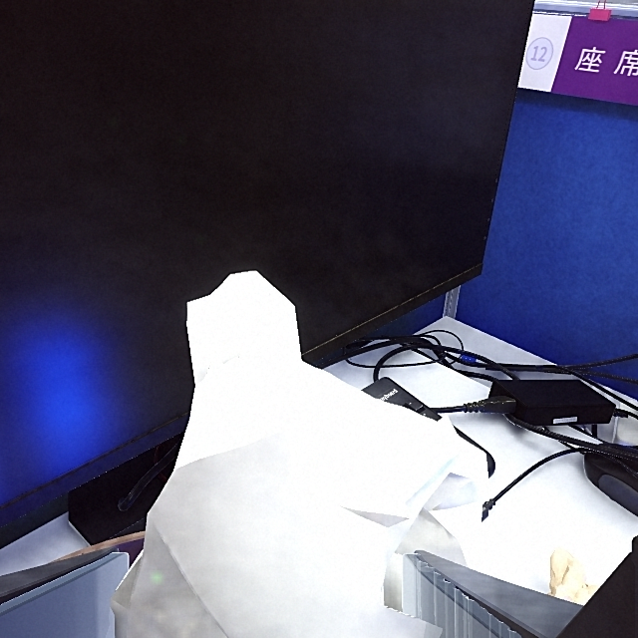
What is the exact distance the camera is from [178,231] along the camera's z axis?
0.379 meters

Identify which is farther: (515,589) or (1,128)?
(1,128)

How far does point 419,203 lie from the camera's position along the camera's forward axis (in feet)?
1.808

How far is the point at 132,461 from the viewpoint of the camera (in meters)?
0.601

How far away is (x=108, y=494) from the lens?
55.8 cm

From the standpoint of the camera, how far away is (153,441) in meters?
0.432

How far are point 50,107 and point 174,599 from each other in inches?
10.55

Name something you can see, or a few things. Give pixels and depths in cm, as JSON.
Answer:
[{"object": "charger", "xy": [564, 404], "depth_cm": 67.6}]

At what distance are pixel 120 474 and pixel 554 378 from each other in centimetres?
58.7

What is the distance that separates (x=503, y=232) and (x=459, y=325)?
0.556 ft

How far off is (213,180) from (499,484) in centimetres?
40.8

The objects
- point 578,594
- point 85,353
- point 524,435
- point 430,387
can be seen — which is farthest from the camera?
point 430,387

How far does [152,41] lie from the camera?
1.047ft

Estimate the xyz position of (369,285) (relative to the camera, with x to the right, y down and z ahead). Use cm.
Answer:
(4.4, -2.9, 54.7)

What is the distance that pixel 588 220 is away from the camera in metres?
0.794

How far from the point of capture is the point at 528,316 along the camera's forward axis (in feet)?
2.961

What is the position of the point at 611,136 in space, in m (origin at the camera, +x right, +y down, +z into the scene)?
(0.347, -0.217, 0.741)

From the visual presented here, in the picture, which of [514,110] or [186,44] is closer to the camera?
[186,44]
